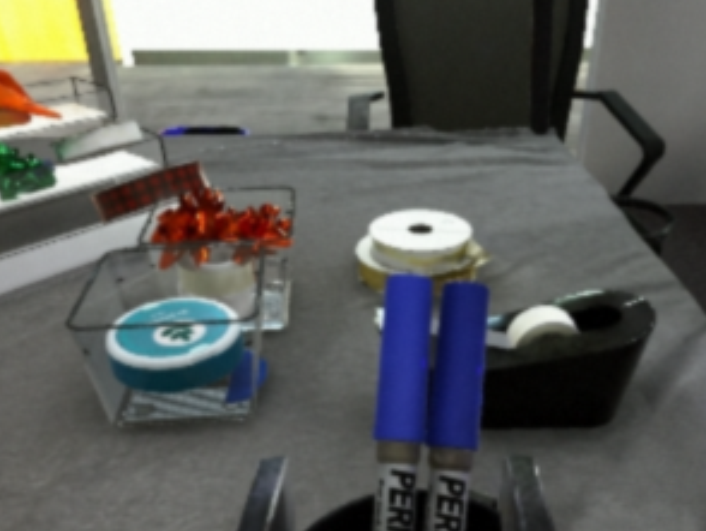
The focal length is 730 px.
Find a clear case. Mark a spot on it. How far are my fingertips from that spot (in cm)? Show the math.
Where the fingertips would meet: pixel (398, 485), depth ~ 17.5 cm
Clear case: pixel (123, 287), depth ~ 46.7 cm
Forward = object depth - fingertip depth = 46.7 - 17.5 = 29.2 cm
Right of the fingertips ~ -18.1 cm
Down from the fingertips ~ -8.2 cm
Total distance = sqrt(forward**2 + right**2 + down**2) = sqrt(29.2**2 + (-18.1)**2 + (-8.2)**2) = 35.3 cm
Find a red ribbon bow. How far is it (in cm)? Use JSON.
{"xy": [195, 229], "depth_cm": 48.1}
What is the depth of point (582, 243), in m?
0.659
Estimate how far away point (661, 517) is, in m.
0.374
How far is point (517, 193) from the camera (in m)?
0.765
